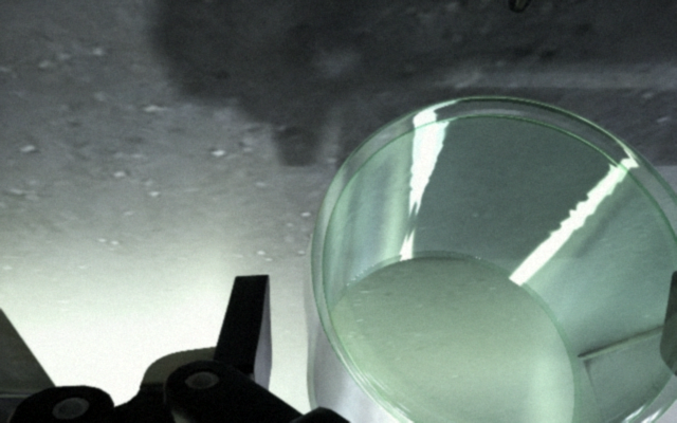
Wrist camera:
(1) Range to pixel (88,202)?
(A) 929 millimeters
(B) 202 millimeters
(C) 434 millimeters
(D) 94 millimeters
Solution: (B)
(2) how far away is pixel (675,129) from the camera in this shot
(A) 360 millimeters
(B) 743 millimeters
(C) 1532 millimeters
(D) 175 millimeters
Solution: (D)
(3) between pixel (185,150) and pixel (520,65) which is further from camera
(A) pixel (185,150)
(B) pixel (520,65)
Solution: (A)
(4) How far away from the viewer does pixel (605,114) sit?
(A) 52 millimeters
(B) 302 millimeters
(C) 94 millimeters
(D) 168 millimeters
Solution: (D)
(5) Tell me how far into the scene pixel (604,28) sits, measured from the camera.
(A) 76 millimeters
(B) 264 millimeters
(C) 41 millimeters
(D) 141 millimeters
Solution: (D)
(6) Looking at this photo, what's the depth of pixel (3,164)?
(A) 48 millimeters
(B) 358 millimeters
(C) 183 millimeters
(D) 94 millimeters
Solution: (C)
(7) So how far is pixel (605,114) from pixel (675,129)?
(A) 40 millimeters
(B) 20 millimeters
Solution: (B)
